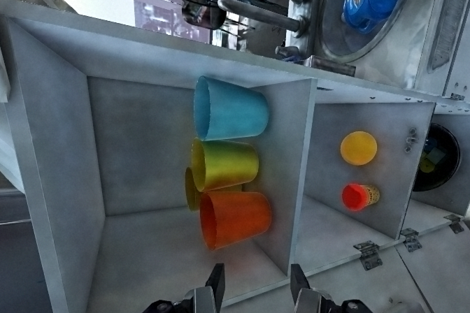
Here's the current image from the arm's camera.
- the orange-red cup at (222, 209) - width: 0.067 meters
- sensor-to-orange-red cup at (222, 209) distance: 0.267 meters
- the blue cup at (230, 104) z distance from camera: 0.257 meters
